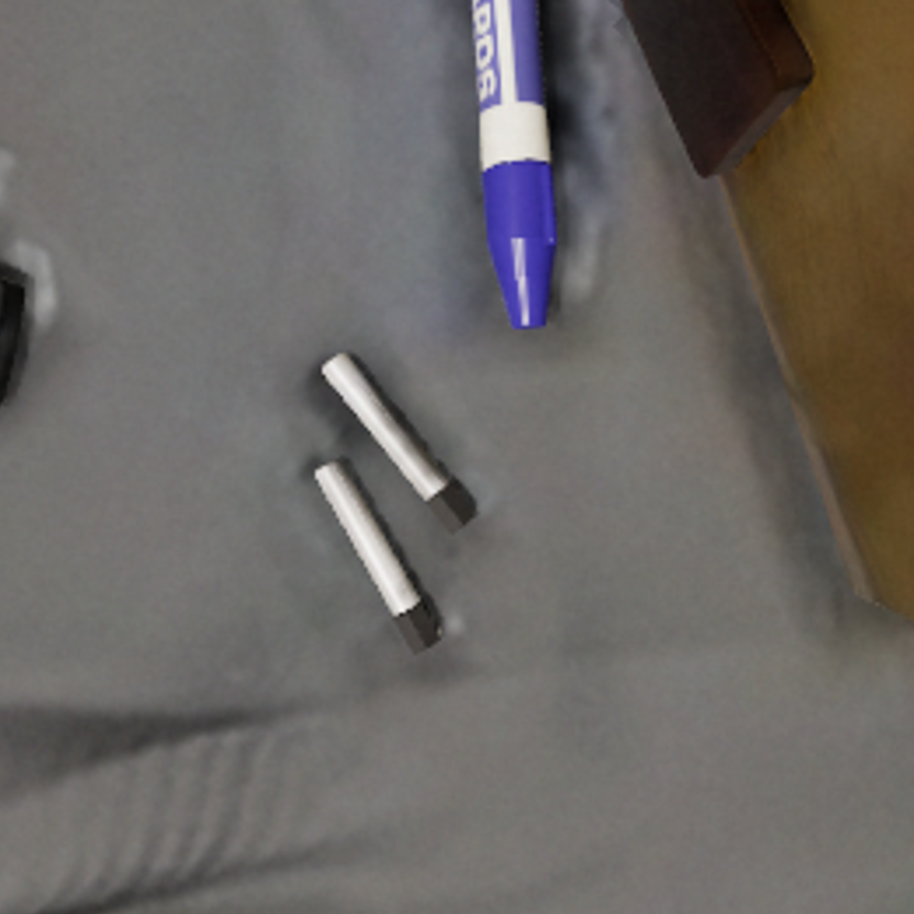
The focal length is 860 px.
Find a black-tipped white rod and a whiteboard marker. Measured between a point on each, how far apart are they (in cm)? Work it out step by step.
Black-tipped white rod: pixel (425, 632), depth: about 17.9 cm
Whiteboard marker: pixel (502, 12), depth: about 17.6 cm
Offset across the image: about 12.9 cm
Depth offset = 17.9 - 17.6 = 0.3 cm
Distance = sqrt(offset across the image^2 + depth offset^2) = sqrt(12.9^2 + 0.3^2) = 12.9 cm
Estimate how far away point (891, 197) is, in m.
0.127
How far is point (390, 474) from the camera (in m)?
0.186
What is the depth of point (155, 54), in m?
0.185
